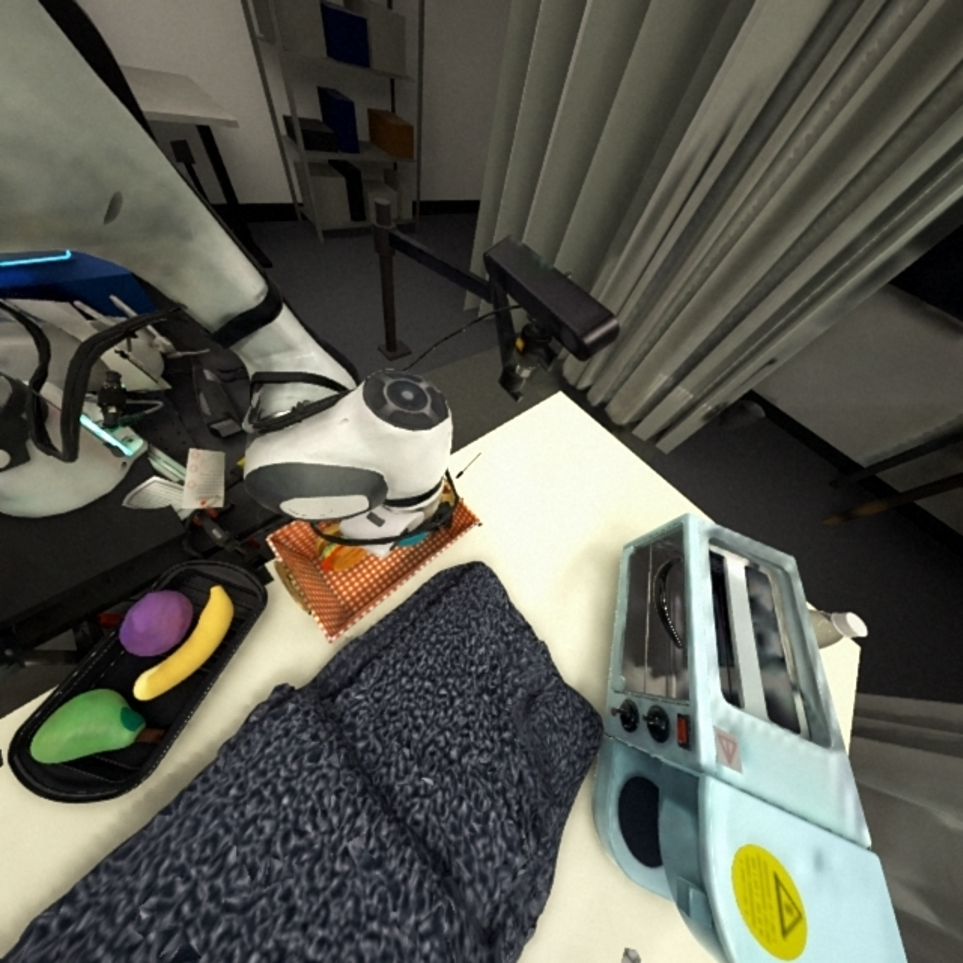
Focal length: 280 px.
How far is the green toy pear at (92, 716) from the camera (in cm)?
30.3
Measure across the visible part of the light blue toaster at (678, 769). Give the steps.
Real size ≈ 31.0 cm
Edges: (592, 794), (839, 725)
Size in the image = √((839 − 592)² + (794 − 725)²) = 256 px
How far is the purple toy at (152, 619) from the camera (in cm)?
35.4
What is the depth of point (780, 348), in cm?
135.8
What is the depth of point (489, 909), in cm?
31.1
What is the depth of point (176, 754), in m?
0.349
